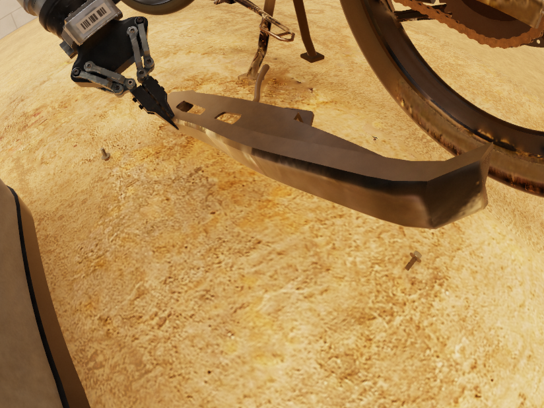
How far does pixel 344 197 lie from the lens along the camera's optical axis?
11.4 centimetres

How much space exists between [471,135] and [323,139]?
1.100ft

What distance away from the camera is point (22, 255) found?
310mm

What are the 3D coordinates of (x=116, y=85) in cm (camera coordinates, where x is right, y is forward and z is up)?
(-14.7, 26.5, 11.8)

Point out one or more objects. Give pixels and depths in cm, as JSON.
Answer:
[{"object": "chain guard", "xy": [347, 170], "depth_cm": 10.4}]

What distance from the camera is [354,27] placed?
0.45 m

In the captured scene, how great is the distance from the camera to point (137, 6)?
1.15 metres

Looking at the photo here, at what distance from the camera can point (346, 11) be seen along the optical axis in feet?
1.44

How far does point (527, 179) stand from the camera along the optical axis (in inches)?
12.35

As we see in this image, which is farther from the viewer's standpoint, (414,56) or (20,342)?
(414,56)

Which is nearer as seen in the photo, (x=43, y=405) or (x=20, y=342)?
(x=43, y=405)

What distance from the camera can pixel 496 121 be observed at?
0.35m

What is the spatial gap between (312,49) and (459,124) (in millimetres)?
460

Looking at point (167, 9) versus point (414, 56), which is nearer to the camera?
point (414, 56)

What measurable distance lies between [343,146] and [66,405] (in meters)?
0.31

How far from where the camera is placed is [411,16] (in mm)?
381

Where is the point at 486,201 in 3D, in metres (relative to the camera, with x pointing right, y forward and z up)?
(0.071, 0.089, 0.003)

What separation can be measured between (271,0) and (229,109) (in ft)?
1.45
